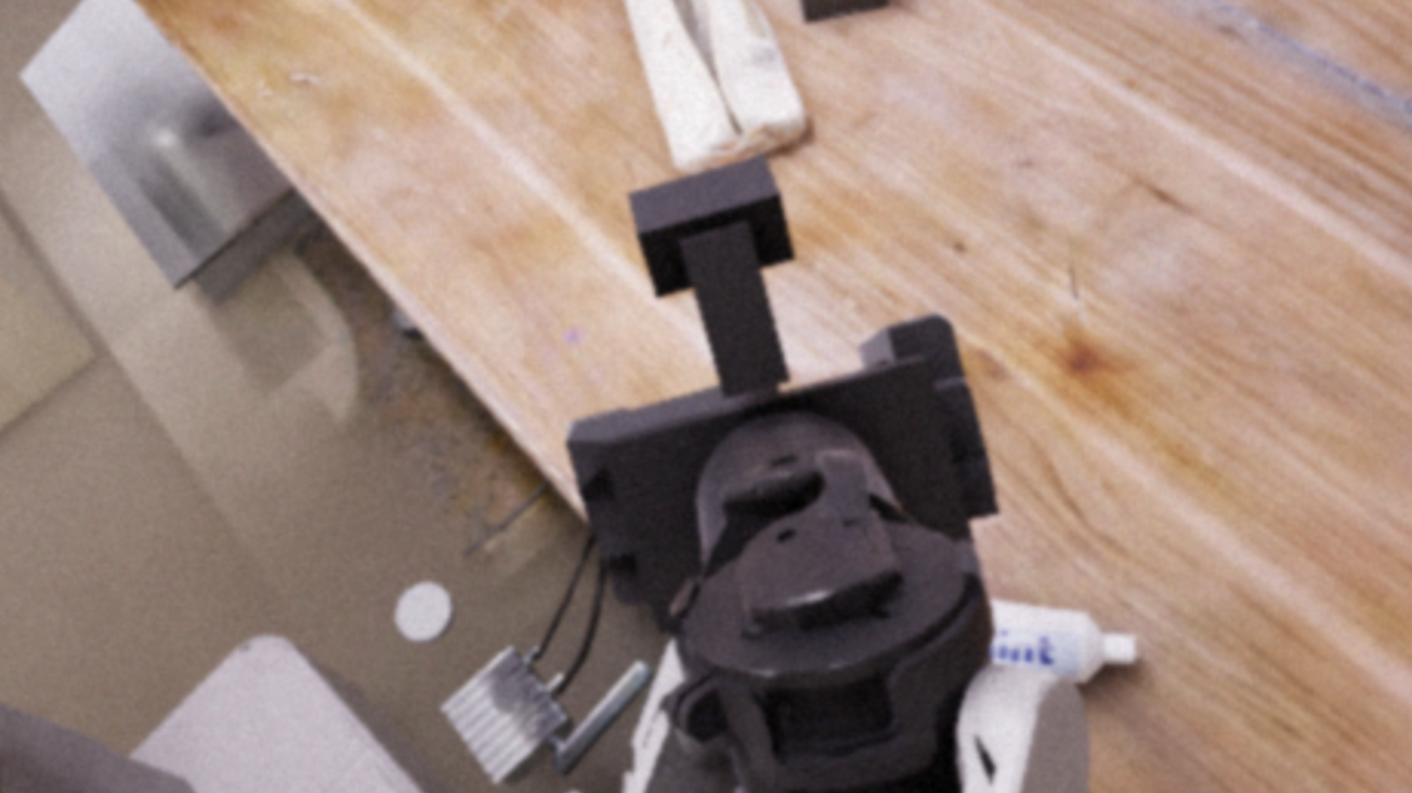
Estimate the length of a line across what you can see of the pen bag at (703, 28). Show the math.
True size ~ 8.3 cm
Edge pixels: (637, 51), (762, 9)
Size in pixels = sqrt((762 - 637)**2 + (51 - 9)**2) = 132 px
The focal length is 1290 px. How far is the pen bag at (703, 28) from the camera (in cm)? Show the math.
Distance = focal length * true size / size in pixels = 1290 * 8.3 / 132 = 81.1 cm
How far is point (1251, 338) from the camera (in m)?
0.66
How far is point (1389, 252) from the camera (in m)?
0.66
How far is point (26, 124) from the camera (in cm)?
219.1
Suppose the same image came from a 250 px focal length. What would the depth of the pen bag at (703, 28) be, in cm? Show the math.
Distance = focal length * true size / size in pixels = 250 * 8.3 / 132 = 15.7 cm
